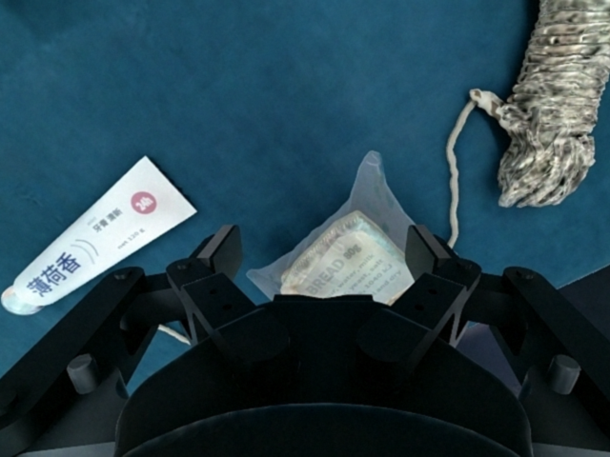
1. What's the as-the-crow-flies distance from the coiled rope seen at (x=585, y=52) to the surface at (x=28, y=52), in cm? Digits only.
33.1
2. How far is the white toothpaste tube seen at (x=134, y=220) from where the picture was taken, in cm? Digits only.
23.5
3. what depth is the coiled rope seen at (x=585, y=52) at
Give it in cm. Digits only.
14.2
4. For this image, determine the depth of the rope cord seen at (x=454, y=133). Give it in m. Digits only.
0.197
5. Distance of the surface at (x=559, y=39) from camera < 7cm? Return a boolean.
False
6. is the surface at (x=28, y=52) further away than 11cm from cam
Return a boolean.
True
